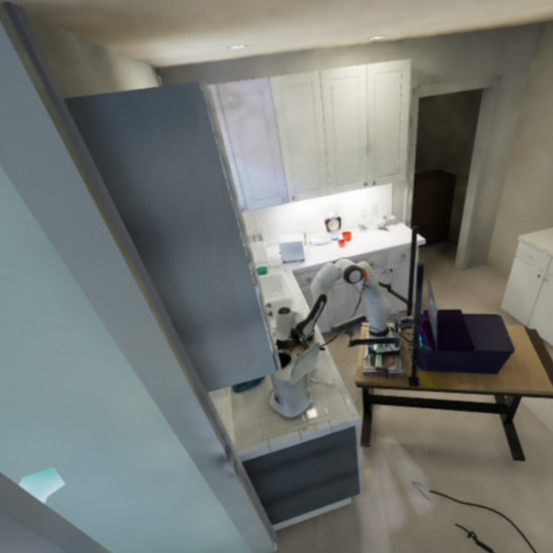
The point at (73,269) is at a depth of 89 cm.
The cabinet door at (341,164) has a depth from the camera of 303 cm.
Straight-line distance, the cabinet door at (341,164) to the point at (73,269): 258 cm.
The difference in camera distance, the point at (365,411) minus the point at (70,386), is 135 cm.
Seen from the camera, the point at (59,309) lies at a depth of 93 cm.
